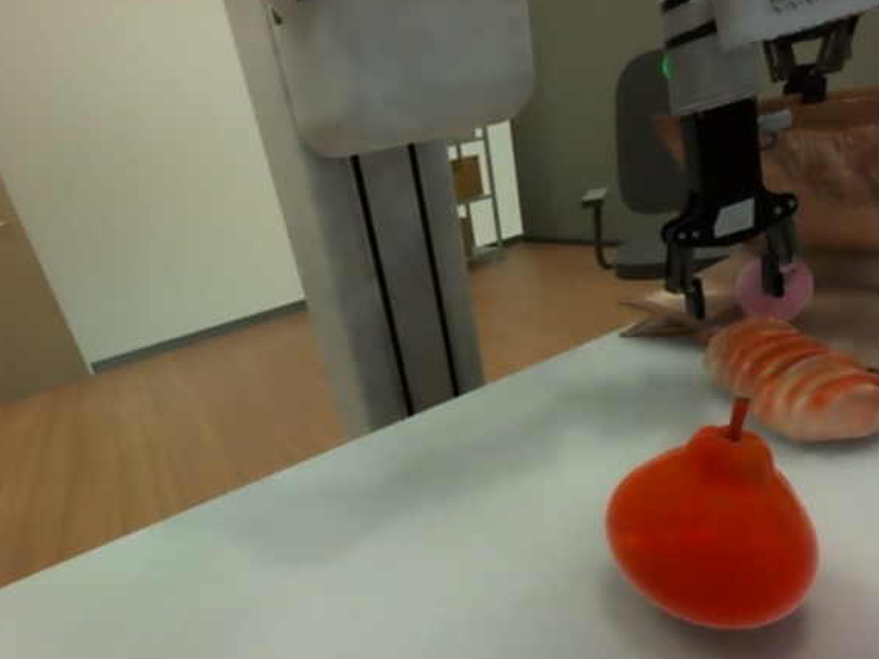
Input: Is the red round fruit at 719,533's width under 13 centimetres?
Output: Yes
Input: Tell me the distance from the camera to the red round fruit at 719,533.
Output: About 22.8 centimetres
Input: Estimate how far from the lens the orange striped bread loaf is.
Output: About 40.0 centimetres
